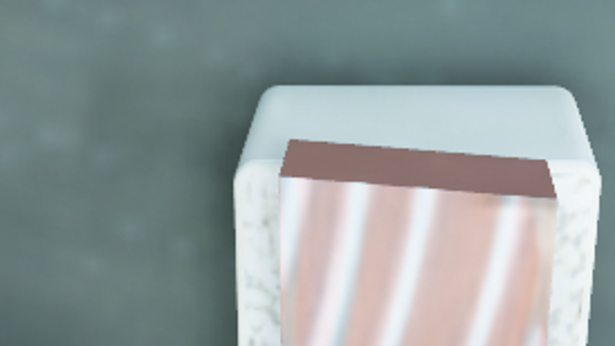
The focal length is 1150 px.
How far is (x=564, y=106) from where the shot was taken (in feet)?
0.395

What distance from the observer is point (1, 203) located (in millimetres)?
139

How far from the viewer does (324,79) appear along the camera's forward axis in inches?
5.07

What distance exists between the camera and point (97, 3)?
0.418ft

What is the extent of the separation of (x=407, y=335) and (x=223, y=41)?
0.042 meters

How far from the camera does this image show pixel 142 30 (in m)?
0.128

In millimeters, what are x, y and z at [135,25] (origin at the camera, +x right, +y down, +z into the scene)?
(-19, -16, 128)

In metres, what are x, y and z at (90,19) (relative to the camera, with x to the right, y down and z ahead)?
(-0.023, -0.017, 0.128)

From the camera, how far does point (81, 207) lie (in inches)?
5.44

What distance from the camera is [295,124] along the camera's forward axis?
0.118 meters

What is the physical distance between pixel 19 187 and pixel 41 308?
0.054ft

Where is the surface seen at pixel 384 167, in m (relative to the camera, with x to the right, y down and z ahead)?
(0.007, 0.000, 0.102)

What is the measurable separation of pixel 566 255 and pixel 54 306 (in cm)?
6.6

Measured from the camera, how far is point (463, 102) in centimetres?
12.2

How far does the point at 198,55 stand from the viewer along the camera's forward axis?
12.9 cm
